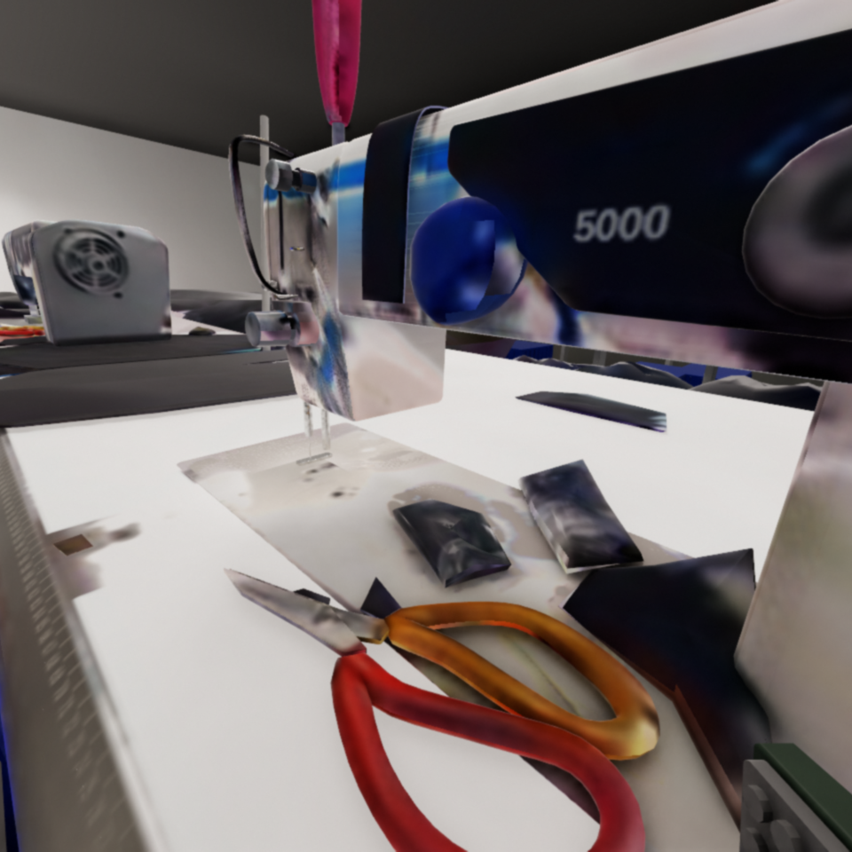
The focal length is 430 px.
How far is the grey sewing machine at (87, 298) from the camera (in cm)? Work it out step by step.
Physical size ≈ 21.1 cm
Edge pixels: (84, 220), (89, 345)
Size in the image = √((89 - 84)² + (345 - 220)²) = 125 px
Distance = focal length · physical size / size in the image = 430 · 21.1 / 125 = 72.6 cm
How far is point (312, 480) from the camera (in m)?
0.346
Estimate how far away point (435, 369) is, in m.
0.332
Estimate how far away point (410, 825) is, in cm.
11.7
